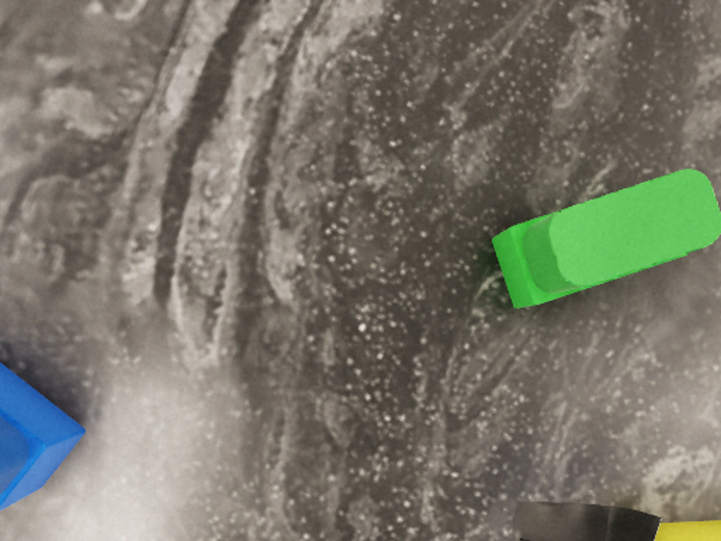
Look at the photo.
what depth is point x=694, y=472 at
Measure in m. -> Roughly 0.233 m.
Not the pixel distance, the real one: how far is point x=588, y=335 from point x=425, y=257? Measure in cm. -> Straight line: 7.5 cm.
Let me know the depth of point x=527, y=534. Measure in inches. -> The camera is 8.6 in from point x=527, y=534.
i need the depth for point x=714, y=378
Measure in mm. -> About 241 mm from the camera.
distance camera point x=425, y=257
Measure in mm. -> I'd say 230 mm.
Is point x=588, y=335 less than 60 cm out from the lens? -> Yes
